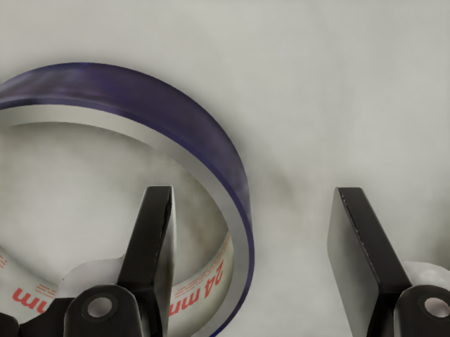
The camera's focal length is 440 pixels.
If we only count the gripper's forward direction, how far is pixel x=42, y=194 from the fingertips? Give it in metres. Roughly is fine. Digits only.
0.01
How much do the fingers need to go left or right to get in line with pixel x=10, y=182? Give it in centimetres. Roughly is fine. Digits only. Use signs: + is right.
-7
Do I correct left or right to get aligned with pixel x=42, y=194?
left
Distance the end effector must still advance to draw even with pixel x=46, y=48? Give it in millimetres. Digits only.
11
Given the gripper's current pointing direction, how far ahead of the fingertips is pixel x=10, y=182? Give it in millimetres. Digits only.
11
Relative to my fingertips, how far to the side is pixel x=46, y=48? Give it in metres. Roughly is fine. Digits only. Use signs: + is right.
-0.05
